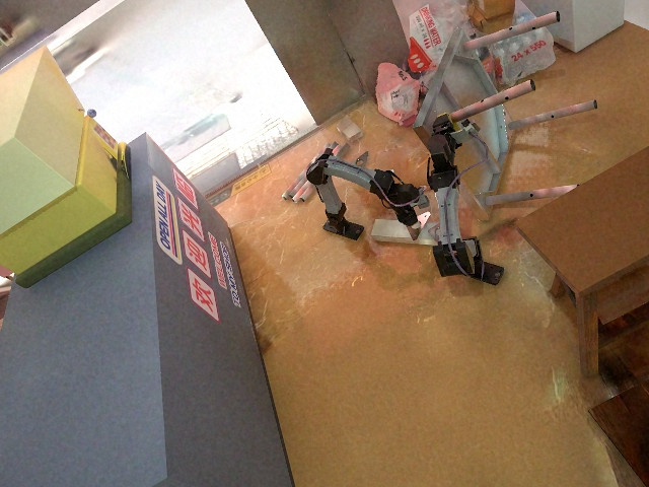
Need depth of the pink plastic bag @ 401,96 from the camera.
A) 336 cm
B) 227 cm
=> B) 227 cm
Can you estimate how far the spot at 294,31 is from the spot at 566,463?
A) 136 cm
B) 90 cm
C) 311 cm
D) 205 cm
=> D) 205 cm
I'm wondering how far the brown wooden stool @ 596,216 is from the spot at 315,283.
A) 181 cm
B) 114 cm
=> B) 114 cm
